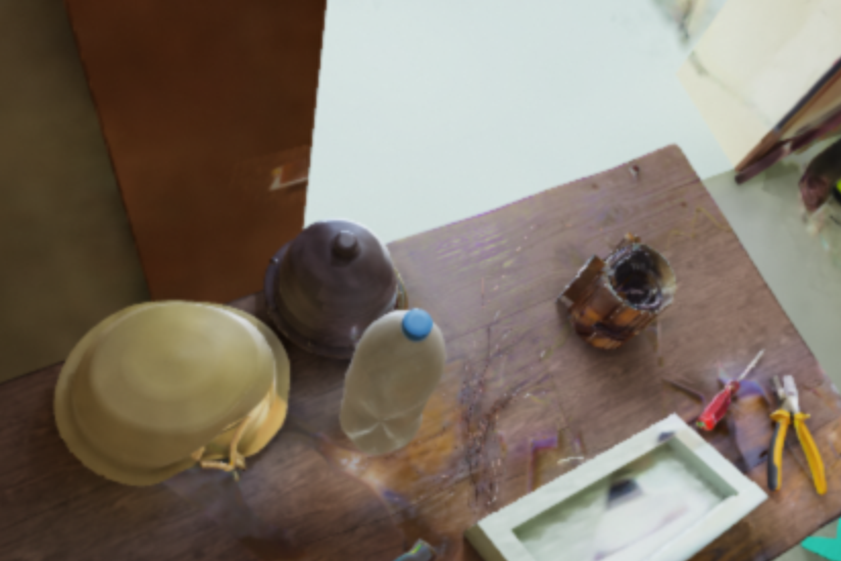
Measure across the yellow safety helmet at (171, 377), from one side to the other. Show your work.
True size ~ 21.1 cm
Opposite edges: (171, 300), (171, 475)
Apparent size = 475 - 300 = 175 px
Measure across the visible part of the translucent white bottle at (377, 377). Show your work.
True size ~ 9.7 cm
Opposite edges: (349, 366), (428, 399)
Apparent size = sqrt((428 - 349)**2 + (399 - 366)**2) = 86 px
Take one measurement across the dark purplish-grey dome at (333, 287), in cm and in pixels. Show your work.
True size ~ 18.4 cm
Opposite edges: (281, 331), (383, 245)
Apparent size = sqrt((383 - 281)**2 + (331 - 245)**2) = 133 px
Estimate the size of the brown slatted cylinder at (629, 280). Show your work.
True size ~ 17.4 cm
Opposite edges: (575, 330), (661, 253)
Apparent size = sqrt((661 - 575)**2 + (330 - 253)**2) = 115 px
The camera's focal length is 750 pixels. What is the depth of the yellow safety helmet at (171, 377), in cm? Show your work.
Depth = focal length * true size / apparent size = 750 * 21.1 / 175 = 90.4 cm
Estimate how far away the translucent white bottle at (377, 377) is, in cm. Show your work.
Depth = focal length * true size / apparent size = 750 * 9.7 / 86 = 84.6 cm
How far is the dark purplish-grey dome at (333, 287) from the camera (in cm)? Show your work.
Depth = focal length * true size / apparent size = 750 * 18.4 / 133 = 103.8 cm
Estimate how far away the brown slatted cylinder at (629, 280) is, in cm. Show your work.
Depth = focal length * true size / apparent size = 750 * 17.4 / 115 = 113.5 cm
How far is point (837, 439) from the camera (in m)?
1.262
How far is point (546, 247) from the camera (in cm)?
123.2
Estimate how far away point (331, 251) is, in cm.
95.3
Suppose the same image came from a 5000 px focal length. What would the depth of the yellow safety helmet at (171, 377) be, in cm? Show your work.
Depth = focal length * true size / apparent size = 5000 * 21.1 / 175 = 602.9 cm
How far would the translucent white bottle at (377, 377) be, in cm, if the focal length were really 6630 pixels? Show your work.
Depth = focal length * true size / apparent size = 6630 * 9.7 / 86 = 747.8 cm
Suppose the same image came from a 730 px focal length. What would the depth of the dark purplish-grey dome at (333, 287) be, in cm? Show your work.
Depth = focal length * true size / apparent size = 730 * 18.4 / 133 = 101.0 cm
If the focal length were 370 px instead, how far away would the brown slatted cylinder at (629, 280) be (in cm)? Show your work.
Depth = focal length * true size / apparent size = 370 * 17.4 / 115 = 56.0 cm
